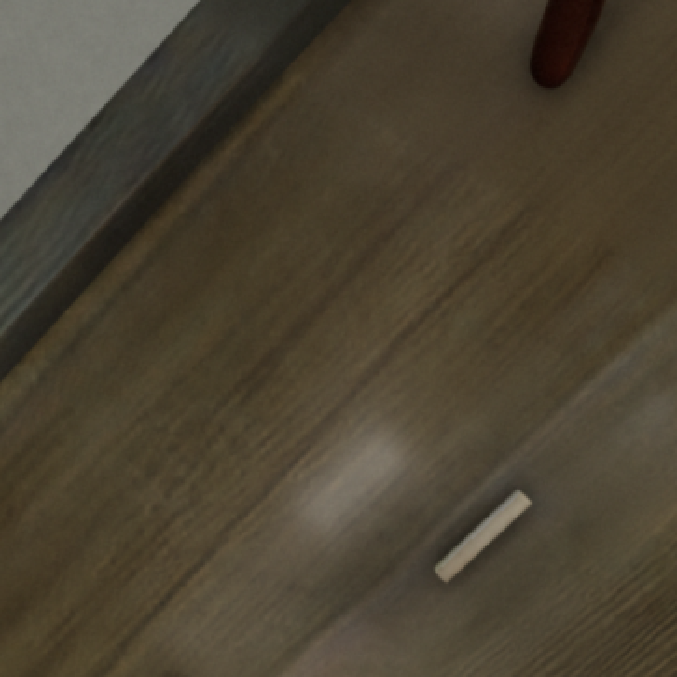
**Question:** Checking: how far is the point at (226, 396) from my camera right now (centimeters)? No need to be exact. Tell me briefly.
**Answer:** Close to 19 cm.

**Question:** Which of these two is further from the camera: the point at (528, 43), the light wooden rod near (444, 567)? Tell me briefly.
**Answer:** the point at (528, 43)

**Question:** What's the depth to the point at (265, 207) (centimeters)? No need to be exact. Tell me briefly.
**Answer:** Depth: 20 cm.

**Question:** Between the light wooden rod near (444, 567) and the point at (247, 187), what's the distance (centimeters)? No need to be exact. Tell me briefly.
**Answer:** Close to 17 cm.

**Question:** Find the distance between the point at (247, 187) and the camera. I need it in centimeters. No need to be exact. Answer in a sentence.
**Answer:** It's 20 cm away.

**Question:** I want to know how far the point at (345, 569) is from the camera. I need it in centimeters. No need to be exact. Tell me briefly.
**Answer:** About 16 cm.

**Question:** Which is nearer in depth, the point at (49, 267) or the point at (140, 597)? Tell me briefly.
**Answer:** The point at (140, 597).

